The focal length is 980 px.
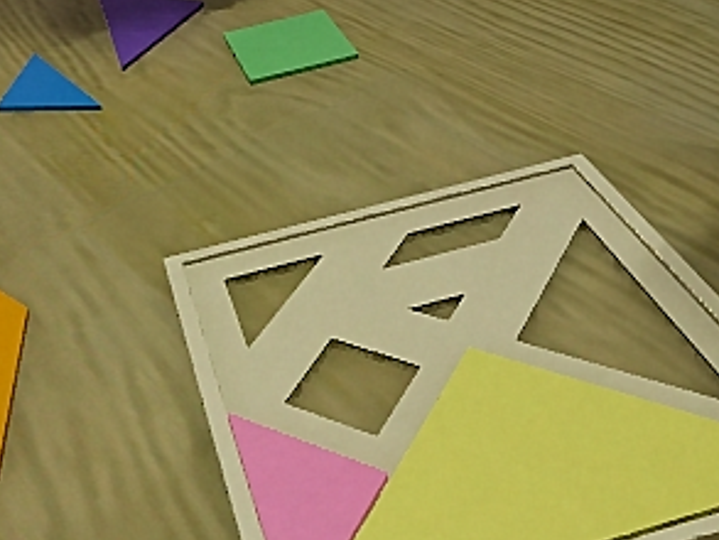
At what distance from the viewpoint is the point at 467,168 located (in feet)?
1.024

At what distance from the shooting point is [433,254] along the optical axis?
28.0 centimetres

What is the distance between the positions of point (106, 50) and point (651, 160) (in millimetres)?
218

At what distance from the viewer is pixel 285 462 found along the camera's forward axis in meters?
0.219

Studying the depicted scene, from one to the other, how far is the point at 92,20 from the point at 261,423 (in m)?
0.252

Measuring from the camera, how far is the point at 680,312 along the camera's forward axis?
0.830 feet

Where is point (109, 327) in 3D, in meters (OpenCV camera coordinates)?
(-0.069, 0.016, 0.264)

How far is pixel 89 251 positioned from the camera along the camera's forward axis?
11.46 inches

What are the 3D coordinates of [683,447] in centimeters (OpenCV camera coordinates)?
(6.9, 3.8, 21.8)

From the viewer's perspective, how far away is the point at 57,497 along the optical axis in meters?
0.220

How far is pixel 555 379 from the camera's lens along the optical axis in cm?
23.5

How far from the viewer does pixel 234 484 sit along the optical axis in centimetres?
21.6

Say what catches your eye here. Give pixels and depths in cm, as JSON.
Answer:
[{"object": "pink small triangle", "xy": [290, 487], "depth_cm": 21.4}, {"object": "yellow triangle", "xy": [634, 465], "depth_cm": 21.5}, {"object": "tangram board", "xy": [504, 300], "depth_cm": 26.0}, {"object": "green square", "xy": [303, 35], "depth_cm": 38.5}, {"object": "purple triangle", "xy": [146, 30], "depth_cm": 39.9}, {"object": "small blue triangle", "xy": [42, 79], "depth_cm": 37.3}]

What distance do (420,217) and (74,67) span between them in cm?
17.5

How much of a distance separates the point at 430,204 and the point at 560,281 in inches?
1.86
